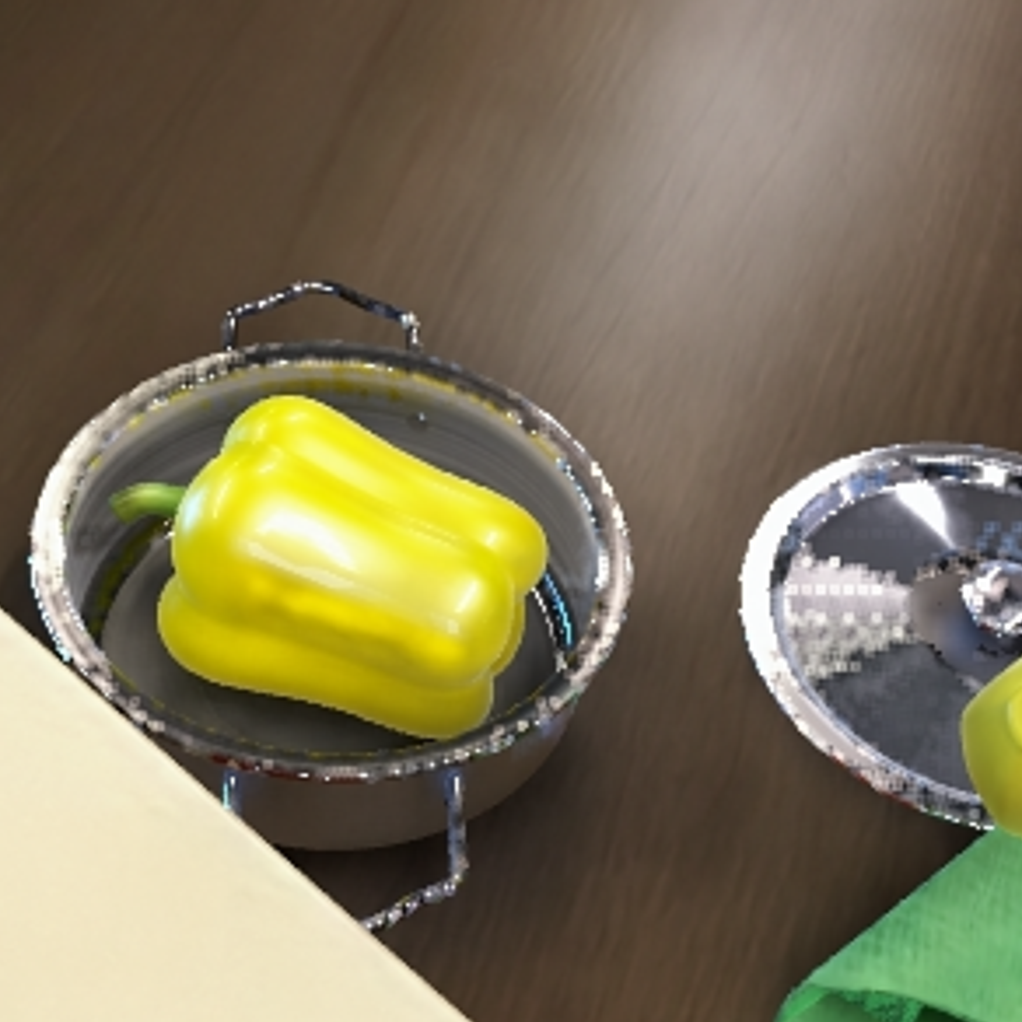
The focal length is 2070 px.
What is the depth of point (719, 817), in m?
0.360
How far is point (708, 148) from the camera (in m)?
0.483
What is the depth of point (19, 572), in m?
0.374
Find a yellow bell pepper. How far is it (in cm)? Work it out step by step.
Position in the image: (334, 603)
Edges: (147, 483), (507, 663)
Apparent size = √((507 − 147)² + (663 − 483)²) = 402 px
Physical size ≈ 7.0 cm
Distance from the camera = focal length × physical size / apparent size = 2070 × 7.0 / 402 = 36.0 cm
